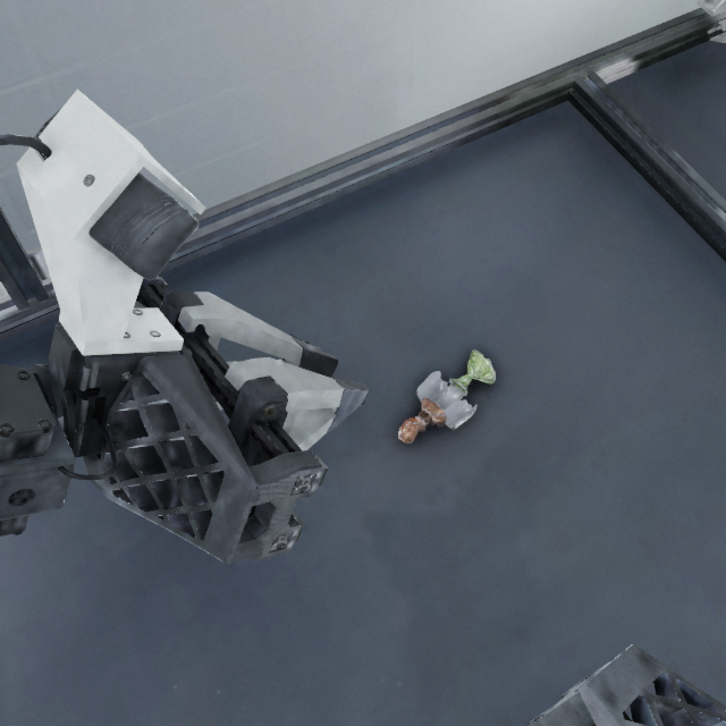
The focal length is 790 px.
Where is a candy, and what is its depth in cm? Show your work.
Position in the image: (438, 402)
Endpoints: (403, 442), (487, 358)
Size in pixels = sqrt((487 - 403)^2 + (442 - 358)^2) = 119 px
Actual size: about 7.5 cm
Depth = focal length * actual size / size in pixels = 790 * 7.5 / 119 = 49.8 cm
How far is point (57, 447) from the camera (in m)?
0.273
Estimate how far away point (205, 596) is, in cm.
42.5
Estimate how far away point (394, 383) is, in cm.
49.0
